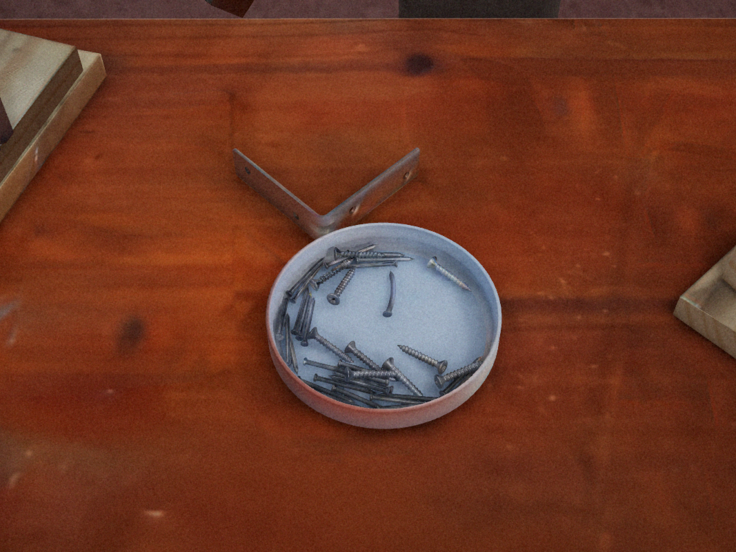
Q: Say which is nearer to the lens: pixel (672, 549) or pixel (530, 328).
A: pixel (672, 549)
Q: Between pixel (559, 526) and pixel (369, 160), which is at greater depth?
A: pixel (369, 160)
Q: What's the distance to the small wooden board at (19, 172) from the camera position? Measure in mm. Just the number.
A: 445
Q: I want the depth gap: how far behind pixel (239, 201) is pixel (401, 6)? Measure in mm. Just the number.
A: 410
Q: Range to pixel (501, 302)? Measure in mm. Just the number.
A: 410
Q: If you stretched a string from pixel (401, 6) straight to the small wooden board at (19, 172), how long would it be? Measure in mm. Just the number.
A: 494
